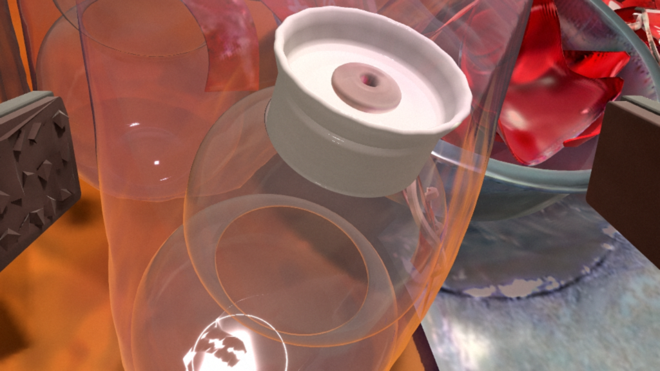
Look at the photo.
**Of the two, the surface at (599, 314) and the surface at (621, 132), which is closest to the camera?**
The surface at (621, 132)

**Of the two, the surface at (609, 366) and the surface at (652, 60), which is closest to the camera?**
The surface at (609, 366)

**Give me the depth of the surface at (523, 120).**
33.7 centimeters

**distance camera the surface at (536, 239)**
31.1 centimeters

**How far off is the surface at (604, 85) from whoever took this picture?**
33.4 centimeters

